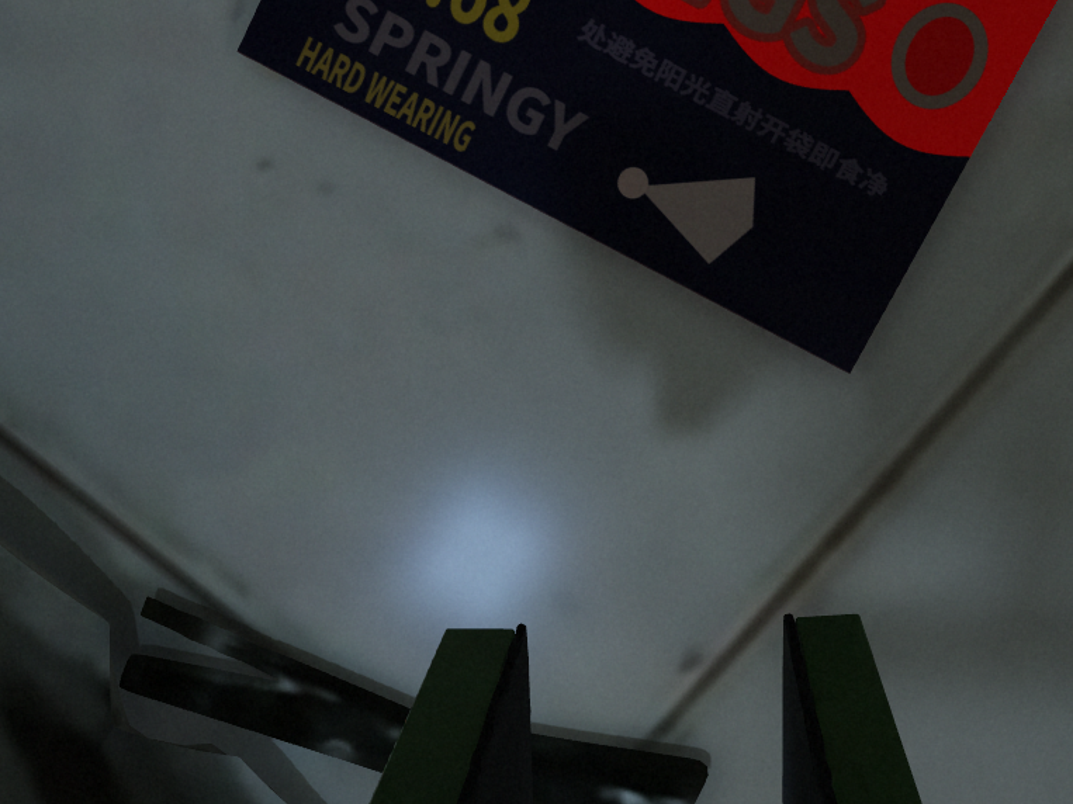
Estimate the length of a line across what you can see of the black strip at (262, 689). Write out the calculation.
Physical span ≈ 1.7 cm
Edges: (246, 729), (278, 653)
Apparent span = sqrt((278 - 246)^2 + (729 - 653)^2) = 82 px
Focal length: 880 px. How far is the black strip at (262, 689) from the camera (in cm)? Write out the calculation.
Depth = focal length * physical span / apparent span = 880 * 1.7 / 82 = 18.2 cm
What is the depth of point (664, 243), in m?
0.165
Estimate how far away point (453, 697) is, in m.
0.083
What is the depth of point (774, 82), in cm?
16.2
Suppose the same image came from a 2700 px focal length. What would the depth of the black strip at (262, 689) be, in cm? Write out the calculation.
Depth = focal length * physical span / apparent span = 2700 * 1.7 / 82 = 56.0 cm
